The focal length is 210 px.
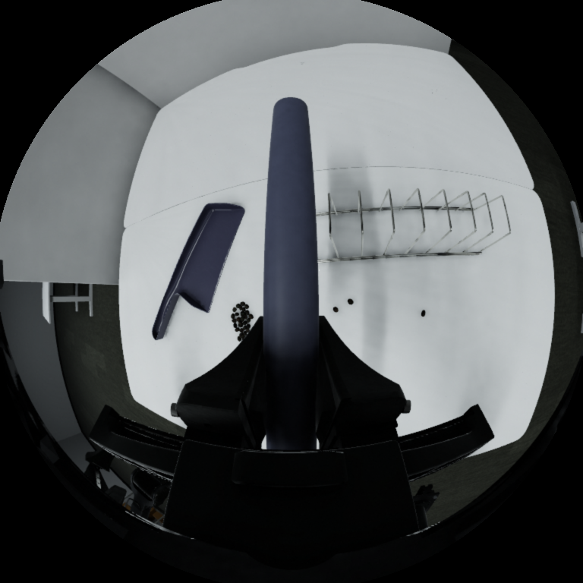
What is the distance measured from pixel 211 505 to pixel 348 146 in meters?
0.450

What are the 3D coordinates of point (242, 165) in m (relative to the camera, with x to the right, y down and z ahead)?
(-0.106, -0.274, 0.381)

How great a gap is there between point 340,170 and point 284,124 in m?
0.271

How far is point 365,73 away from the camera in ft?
0.969

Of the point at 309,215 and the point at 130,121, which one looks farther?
the point at 130,121

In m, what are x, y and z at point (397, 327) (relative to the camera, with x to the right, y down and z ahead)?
(0.169, 0.058, 0.296)

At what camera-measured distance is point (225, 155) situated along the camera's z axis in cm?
39.7

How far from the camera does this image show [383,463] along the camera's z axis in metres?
0.025

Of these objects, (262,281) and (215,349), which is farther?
(215,349)

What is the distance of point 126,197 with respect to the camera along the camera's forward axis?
519 millimetres

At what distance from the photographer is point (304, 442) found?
8.1 centimetres

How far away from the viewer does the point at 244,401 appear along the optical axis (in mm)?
53

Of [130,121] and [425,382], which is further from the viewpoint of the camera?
[130,121]

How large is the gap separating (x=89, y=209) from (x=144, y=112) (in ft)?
1.650

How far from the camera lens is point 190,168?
1.403 feet

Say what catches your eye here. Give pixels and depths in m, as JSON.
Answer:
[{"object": "grey purple brush", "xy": [284, 312], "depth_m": 0.087}, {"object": "silver wire rack", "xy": [347, 210], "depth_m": 0.309}, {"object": "grey purple dustpan", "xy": [210, 262], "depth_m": 0.394}]

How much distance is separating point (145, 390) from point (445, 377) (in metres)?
0.772

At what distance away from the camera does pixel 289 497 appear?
21 millimetres
